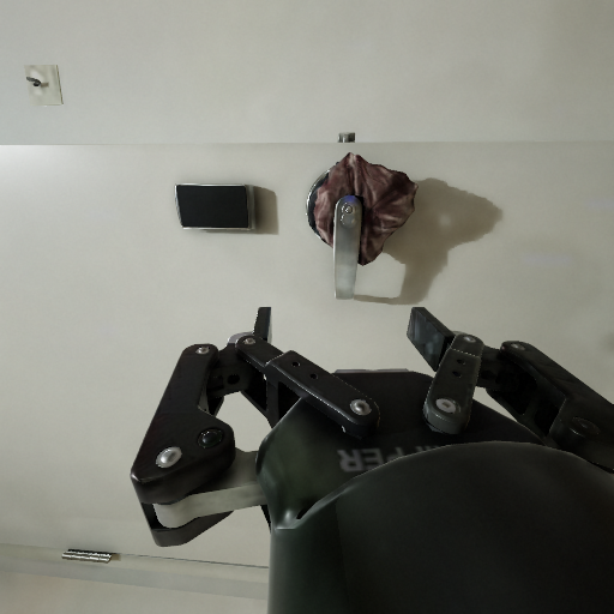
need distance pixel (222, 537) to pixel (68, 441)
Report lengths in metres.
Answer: ~0.397 m
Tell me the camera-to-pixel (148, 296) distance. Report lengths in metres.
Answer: ~0.391 m
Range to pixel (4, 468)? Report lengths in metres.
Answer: ~0.569 m
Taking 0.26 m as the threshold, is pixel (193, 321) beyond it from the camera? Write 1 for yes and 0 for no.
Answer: 1
